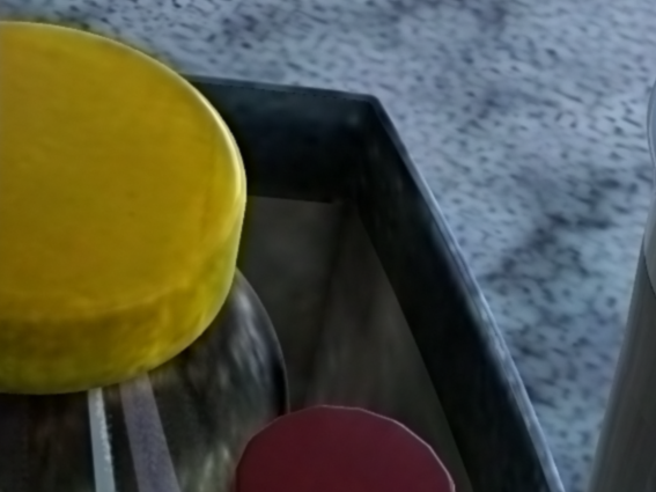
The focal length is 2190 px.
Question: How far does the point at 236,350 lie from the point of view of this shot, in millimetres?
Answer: Estimated at 295 millimeters.

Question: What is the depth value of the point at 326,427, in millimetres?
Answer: It's 229 millimeters away.

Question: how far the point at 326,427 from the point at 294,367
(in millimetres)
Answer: 179 millimeters or so.

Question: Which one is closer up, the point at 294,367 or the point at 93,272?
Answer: the point at 93,272

